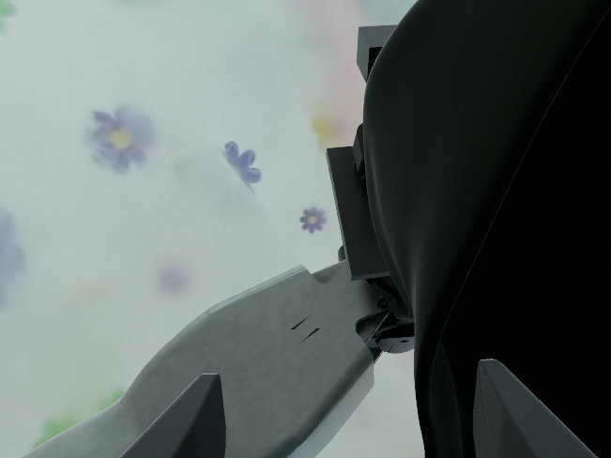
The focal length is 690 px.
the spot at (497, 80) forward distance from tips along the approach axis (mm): 22
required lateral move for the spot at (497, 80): right
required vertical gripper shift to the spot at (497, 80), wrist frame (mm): up by 45
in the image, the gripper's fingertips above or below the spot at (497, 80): below
